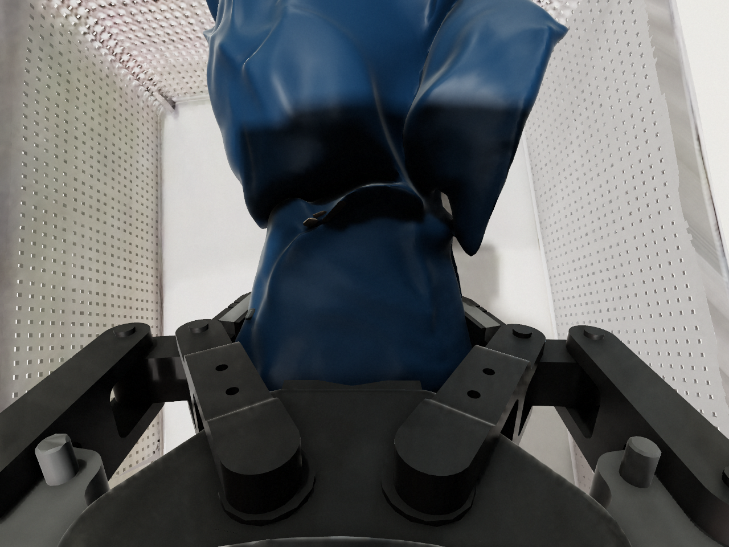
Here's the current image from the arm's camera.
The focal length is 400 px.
Operator: Looking at this photo, what's the depth of the surface at (608, 146)? Use cm. No need to be exact. Digits only.
Robot: 21
Operator: Looking at this photo, what's the depth of the surface at (463, 404)? Use cm. No need to be exact. Digits only.
Robot: 7
Operator: Looking at this photo, what's the depth of the surface at (70, 19)? Use cm. No need to be exact. Digits only.
Robot: 20
Operator: Looking at this photo, what's the depth of the surface at (62, 387)? Use cm. No need to be exact. Digits only.
Robot: 8
Operator: Looking at this photo, what's the depth of the surface at (460, 368)? Use cm. No need to be exact. Digits only.
Robot: 8
